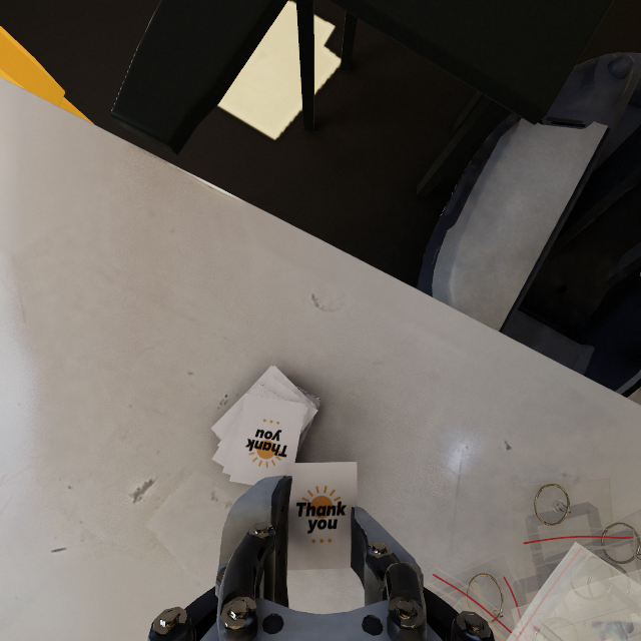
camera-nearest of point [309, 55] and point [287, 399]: point [287, 399]
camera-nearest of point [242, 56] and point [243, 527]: point [243, 527]
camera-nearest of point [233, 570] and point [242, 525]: point [233, 570]
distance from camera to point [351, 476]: 16 cm
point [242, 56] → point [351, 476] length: 45 cm
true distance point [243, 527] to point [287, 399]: 8 cm
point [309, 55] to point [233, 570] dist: 86 cm
